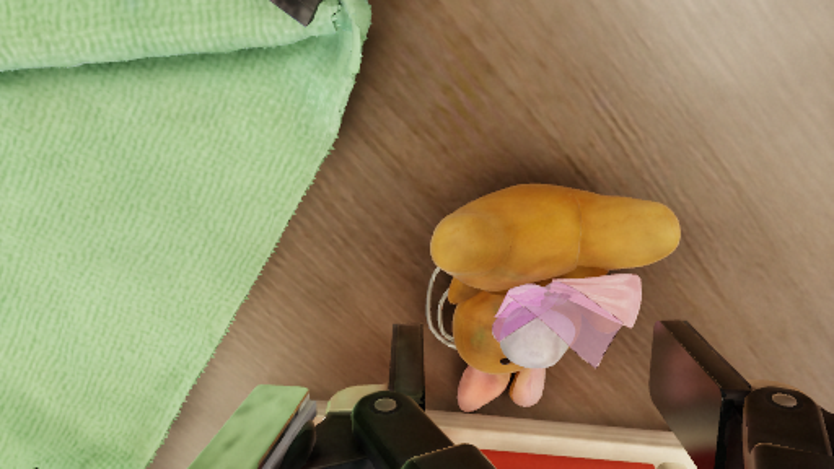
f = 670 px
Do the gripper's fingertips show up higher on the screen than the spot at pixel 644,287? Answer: No.
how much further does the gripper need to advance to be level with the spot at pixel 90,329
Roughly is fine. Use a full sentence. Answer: Along the tool axis, the spot at pixel 90,329 sits beyond the tool tip by 3 cm.
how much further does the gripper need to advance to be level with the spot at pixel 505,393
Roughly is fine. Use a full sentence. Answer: Along the tool axis, the spot at pixel 505,393 sits beyond the tool tip by 4 cm.
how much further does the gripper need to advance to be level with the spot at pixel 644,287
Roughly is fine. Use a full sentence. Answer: Along the tool axis, the spot at pixel 644,287 sits beyond the tool tip by 3 cm.
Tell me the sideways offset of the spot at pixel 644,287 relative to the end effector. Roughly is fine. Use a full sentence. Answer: Measured sideways from the fingers, the position of the spot at pixel 644,287 is 4 cm right.
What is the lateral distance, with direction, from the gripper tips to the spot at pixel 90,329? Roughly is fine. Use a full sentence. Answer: For the fingers to line up with the spot at pixel 90,329, the hand should shift 13 cm left.
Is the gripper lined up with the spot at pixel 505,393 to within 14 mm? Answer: no
